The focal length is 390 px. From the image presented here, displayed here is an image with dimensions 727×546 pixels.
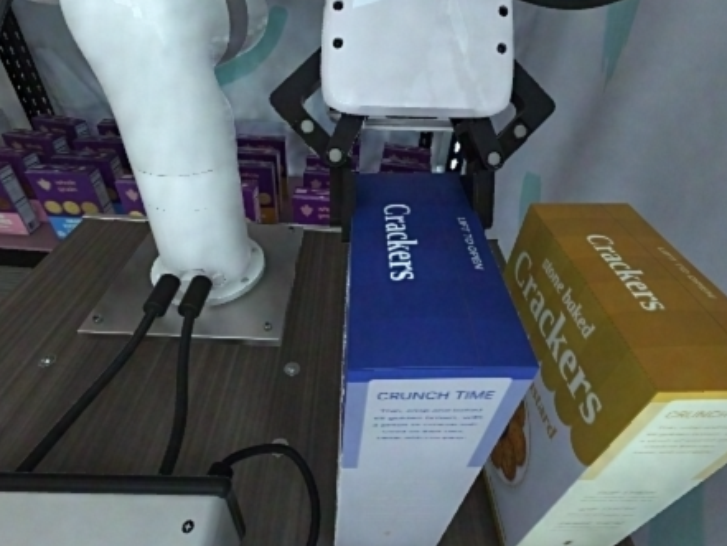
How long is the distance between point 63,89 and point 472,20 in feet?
4.58

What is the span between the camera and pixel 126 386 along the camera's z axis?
1.213 ft

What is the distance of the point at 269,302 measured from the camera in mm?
441

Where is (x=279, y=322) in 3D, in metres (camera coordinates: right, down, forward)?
(-0.088, 0.049, 0.421)

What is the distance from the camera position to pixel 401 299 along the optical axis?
157 mm

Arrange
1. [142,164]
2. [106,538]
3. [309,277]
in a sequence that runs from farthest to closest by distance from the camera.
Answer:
[309,277]
[142,164]
[106,538]

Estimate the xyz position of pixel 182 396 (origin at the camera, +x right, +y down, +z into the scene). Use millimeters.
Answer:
(-144, 96, 324)

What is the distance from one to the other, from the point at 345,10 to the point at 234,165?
23.0cm

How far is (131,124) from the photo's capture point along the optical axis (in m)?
0.31

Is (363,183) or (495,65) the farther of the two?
(363,183)

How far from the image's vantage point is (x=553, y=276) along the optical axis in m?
0.23

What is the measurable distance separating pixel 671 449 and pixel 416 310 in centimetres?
14.2

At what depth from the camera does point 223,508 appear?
9.27 inches

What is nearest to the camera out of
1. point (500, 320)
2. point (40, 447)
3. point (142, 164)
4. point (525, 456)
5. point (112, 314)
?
point (500, 320)

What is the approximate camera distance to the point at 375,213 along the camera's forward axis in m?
0.20

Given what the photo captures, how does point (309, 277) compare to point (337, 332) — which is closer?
point (337, 332)

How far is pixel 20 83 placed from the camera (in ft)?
3.70

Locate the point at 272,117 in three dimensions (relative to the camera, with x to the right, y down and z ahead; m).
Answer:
(-0.280, -0.484, 1.177)

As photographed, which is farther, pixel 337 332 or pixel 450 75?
pixel 337 332

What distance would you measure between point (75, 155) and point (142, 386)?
84.5cm

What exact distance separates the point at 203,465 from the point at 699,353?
331 millimetres

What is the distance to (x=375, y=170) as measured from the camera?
4.261 ft

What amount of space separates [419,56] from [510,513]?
0.30 m
